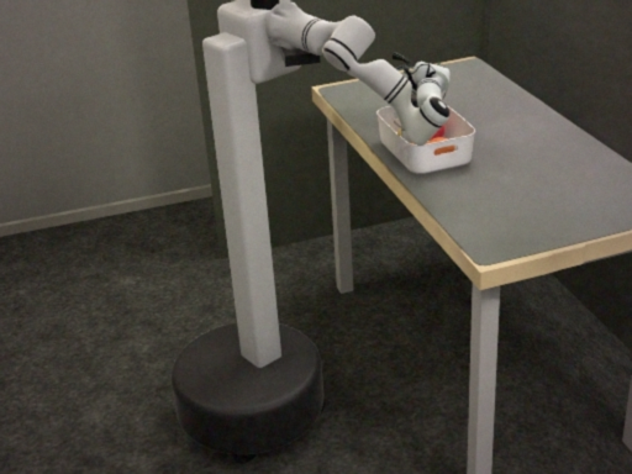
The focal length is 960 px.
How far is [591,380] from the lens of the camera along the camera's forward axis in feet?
9.916

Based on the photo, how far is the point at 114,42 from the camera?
3.790 m

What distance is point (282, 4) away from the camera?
7.712 feet

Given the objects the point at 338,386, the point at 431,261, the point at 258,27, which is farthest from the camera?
the point at 431,261

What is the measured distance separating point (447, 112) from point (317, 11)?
1330mm

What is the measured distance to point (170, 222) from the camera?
13.276 ft

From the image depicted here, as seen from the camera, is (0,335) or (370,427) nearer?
(370,427)

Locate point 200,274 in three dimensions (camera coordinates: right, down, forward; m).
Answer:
(-0.441, 0.144, 3.687)

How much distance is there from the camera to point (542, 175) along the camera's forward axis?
8.356 ft

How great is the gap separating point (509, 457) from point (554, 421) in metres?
0.213

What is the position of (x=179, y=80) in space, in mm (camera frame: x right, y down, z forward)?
(-558, -638, 3943)

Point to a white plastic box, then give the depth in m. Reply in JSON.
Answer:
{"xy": [414, 153], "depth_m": 2.555}

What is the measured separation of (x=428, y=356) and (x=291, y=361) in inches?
21.67

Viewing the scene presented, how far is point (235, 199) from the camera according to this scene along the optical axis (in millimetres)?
2559

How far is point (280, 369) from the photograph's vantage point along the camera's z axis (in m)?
2.820

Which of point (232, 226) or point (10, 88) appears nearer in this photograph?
point (232, 226)

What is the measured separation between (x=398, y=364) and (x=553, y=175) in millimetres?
910

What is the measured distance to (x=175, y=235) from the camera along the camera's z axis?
3956mm
